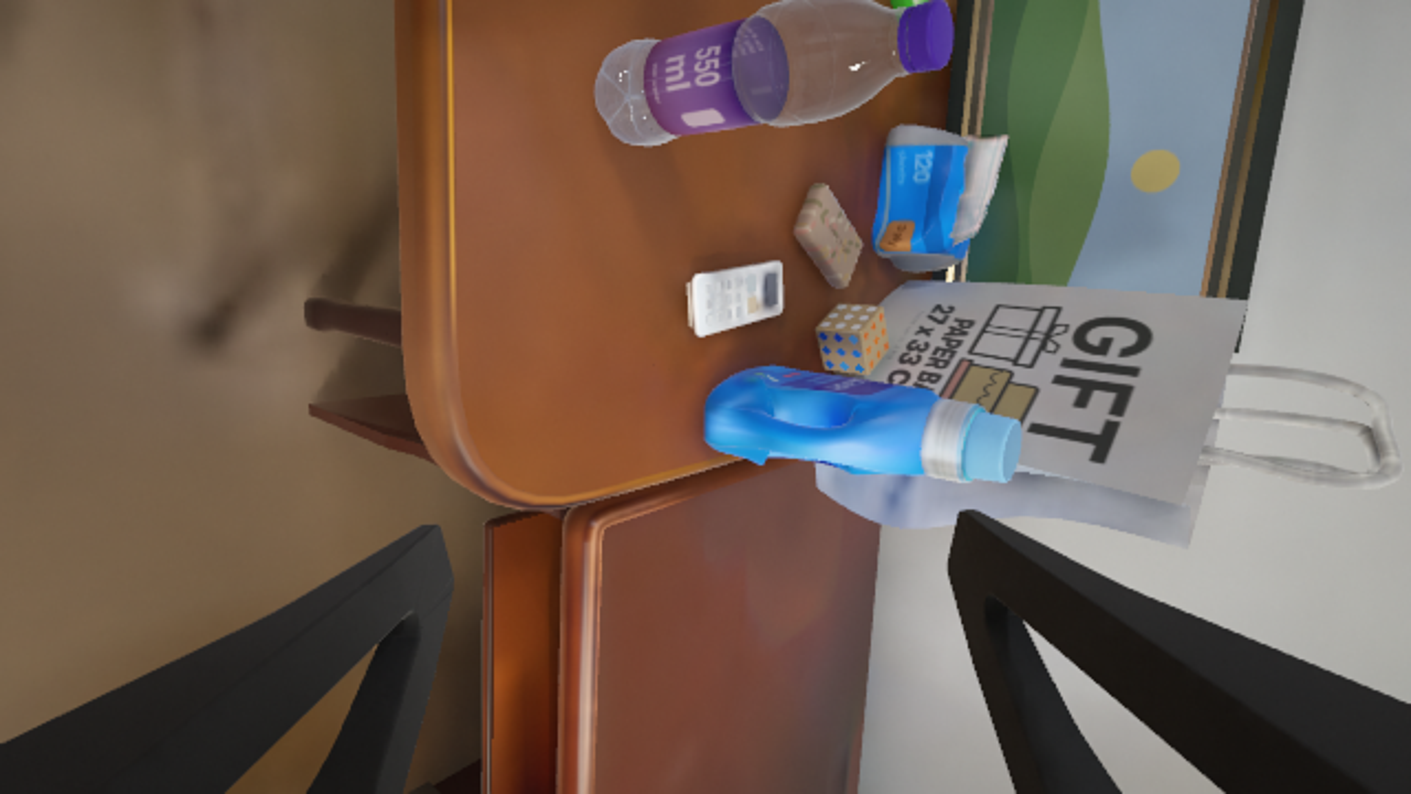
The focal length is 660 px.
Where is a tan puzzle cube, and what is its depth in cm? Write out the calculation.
Position in the image: (847, 338)
Endpoints: (818, 339), (888, 339)
Apparent size = 888 - 818 = 70 px
True size ≈ 7.5 cm
Distance from the camera = focal length × true size / apparent size = 660 × 7.5 / 70 = 70.7 cm
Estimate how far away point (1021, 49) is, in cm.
81.3
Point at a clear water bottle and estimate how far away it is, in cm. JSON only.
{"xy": [737, 67], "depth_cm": 36.0}
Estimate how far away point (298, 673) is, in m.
0.074
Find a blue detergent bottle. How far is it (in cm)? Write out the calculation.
Position in the image: (755, 413)
Endpoints: (703, 409), (967, 434)
Apparent size = √((967 - 703)² + (434 - 409)²) = 265 px
True size ≈ 20.8 cm
Distance from the camera = focal length × true size / apparent size = 660 × 20.8 / 265 = 51.8 cm
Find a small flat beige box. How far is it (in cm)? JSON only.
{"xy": [825, 241], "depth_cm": 65.2}
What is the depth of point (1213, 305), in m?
0.644
